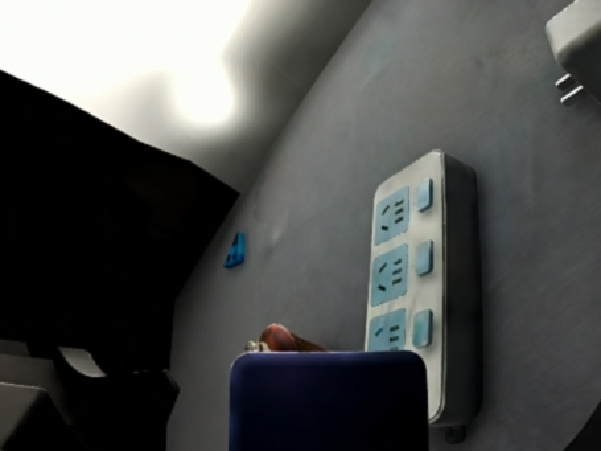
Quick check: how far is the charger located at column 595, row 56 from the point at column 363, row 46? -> 36.7cm
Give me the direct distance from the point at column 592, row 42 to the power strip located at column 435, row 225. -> 13.4cm
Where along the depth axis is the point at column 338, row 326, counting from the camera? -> 39.3cm
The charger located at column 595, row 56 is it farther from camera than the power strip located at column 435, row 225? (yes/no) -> no
